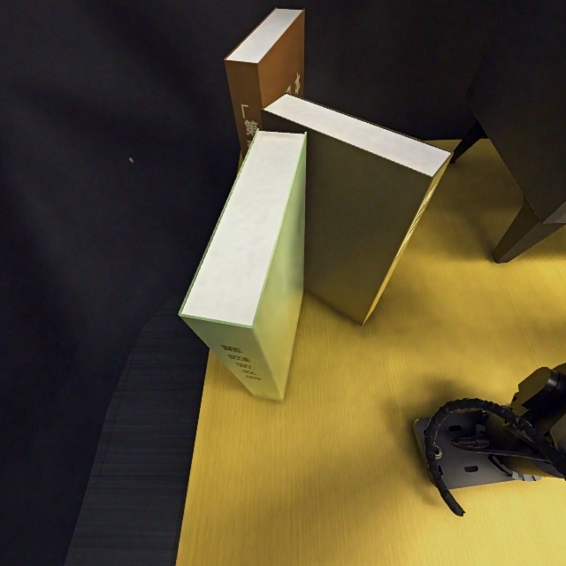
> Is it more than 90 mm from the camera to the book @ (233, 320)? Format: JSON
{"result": true}
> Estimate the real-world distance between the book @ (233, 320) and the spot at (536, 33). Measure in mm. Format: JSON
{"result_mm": 538}
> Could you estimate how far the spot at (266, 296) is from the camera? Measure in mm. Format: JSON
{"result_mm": 159}
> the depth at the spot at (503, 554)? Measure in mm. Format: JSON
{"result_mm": 285}
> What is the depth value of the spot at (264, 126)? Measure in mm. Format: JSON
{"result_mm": 262}
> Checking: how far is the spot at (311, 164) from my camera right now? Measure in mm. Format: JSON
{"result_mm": 257}
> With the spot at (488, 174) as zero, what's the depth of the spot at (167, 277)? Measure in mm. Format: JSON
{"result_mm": 607}
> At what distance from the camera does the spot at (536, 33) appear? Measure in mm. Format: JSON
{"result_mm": 359}
